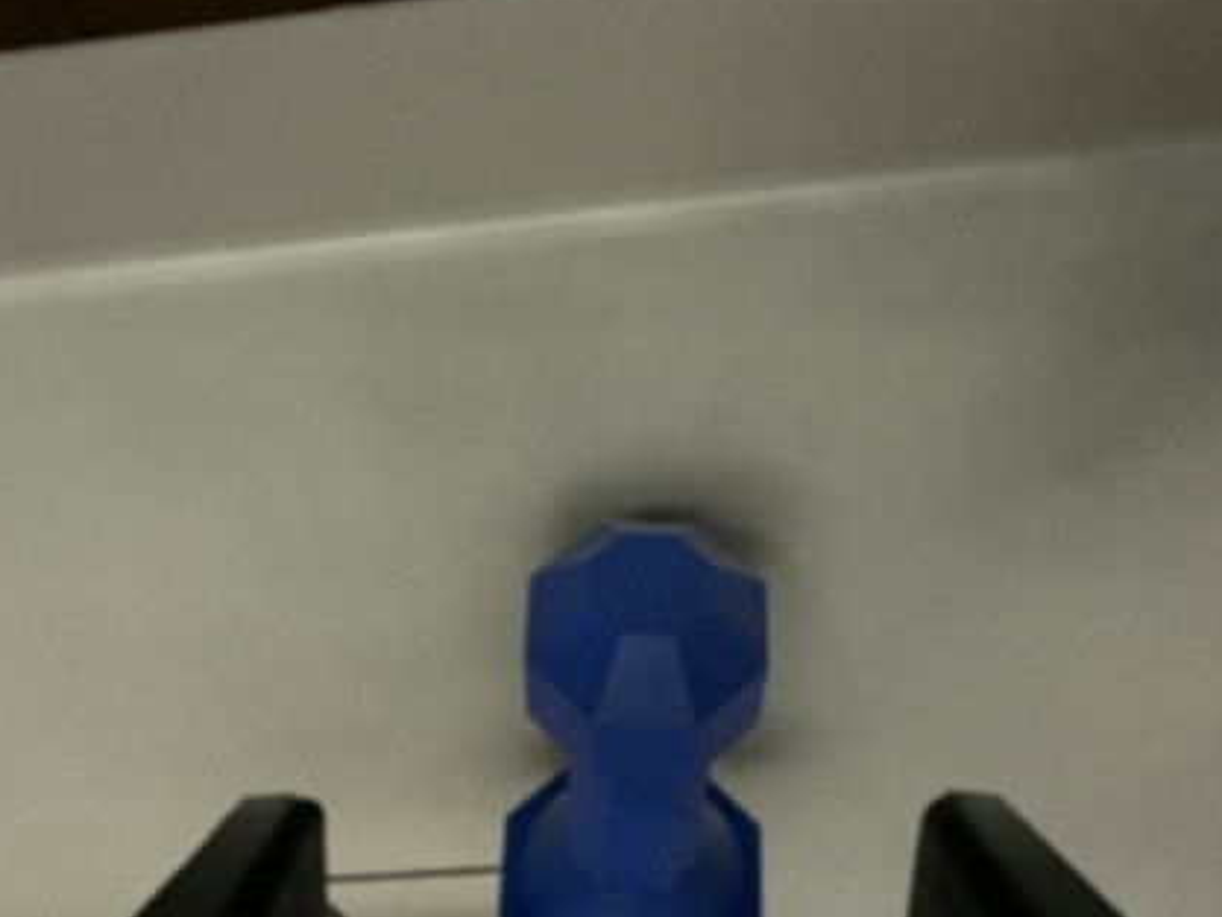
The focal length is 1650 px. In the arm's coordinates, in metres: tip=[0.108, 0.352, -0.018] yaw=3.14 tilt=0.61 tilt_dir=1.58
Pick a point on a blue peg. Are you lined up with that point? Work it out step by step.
Blue peg: at (631, 648)
Going straight down, the gripper lands at: (622, 726)
Gap right in the picture ≈ 0.000 m
Gap up in the picture ≈ 0.004 m
Picture right, in the arm's axes = (cos(yaw), sin(yaw)) = (cos(3.14), sin(3.14)) = (-1.000, 0.002)
Picture up, in the arm's axes = (-sin(yaw), cos(yaw)) = (-0.002, -1.000)
Move = gap right × picture right + gap up × picture up = 0.000 × (-1.000, 0.002) + 0.004 × (-0.002, -1.000) = (0.000, -0.004) m
New position = tip + move = (0.108, 0.352) + (0.000, -0.004) = (0.108, 0.348) m
Length of the move = √(0.000² + (-0.004)²) = 0.004 m
Lined up (within 0.02 m)? 0.004 < 0.02, so yes
